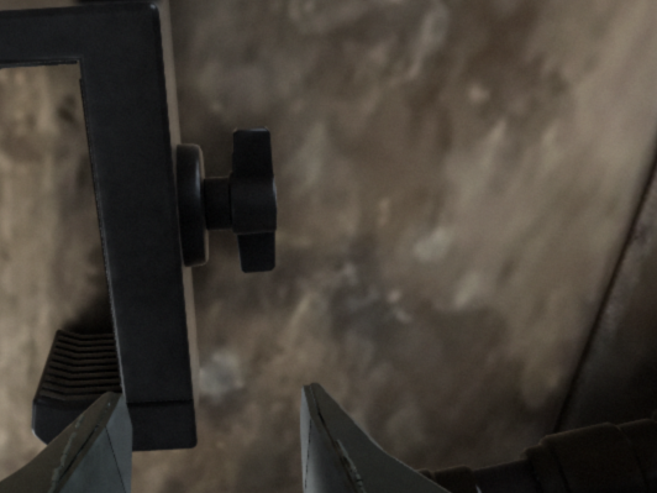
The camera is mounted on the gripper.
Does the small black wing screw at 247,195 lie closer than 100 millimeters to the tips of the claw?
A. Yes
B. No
A
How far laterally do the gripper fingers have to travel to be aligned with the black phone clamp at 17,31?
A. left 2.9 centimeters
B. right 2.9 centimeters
A
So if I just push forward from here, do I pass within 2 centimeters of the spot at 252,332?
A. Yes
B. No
B
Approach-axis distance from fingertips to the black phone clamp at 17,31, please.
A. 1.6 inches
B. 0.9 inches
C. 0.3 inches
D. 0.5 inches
A
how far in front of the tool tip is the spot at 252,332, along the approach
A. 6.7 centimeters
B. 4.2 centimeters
B
